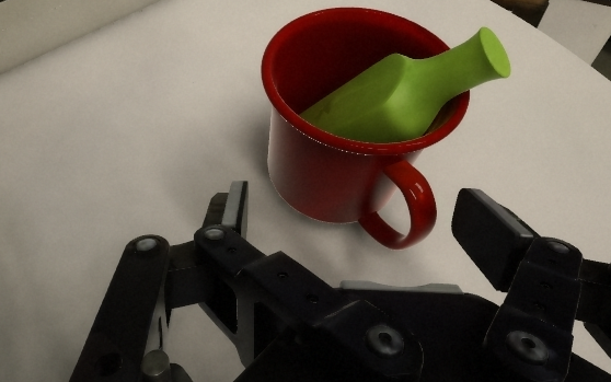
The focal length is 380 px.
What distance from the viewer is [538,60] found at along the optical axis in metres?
0.32

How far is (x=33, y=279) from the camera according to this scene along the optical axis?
0.608ft

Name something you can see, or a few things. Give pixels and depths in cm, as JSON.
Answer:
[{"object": "red mug", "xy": [349, 185], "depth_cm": 18.2}]

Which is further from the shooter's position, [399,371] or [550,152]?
[550,152]

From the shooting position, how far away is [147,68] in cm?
26.7

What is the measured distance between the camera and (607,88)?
12.19 inches

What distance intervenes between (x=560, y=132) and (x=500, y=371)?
261 millimetres

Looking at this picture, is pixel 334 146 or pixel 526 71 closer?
pixel 334 146

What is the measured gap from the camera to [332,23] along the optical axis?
19.4 cm

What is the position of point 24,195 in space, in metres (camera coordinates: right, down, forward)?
(-0.165, 0.003, 0.207)

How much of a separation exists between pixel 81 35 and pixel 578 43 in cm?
100.5

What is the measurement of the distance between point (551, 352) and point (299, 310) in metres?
0.04

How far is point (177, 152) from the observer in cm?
23.4

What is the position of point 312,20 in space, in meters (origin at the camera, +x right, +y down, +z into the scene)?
(0.003, -0.086, 0.188)

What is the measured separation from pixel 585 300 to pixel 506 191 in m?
0.14

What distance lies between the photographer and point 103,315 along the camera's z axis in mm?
78

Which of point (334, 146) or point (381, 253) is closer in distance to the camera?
point (334, 146)

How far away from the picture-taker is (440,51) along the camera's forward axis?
7.33 inches
